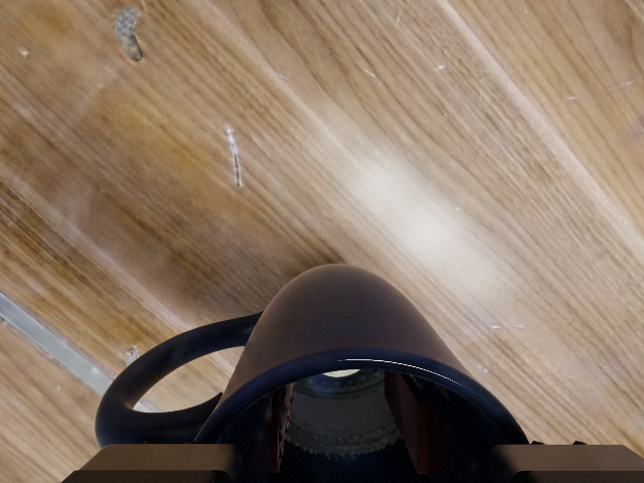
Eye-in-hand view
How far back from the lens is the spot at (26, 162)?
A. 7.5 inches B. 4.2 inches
A. 7.5 inches
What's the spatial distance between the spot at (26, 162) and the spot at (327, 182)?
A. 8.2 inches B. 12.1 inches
A. 8.2 inches
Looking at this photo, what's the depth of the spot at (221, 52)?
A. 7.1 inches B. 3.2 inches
A. 7.1 inches
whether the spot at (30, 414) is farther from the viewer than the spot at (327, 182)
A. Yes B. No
A. Yes
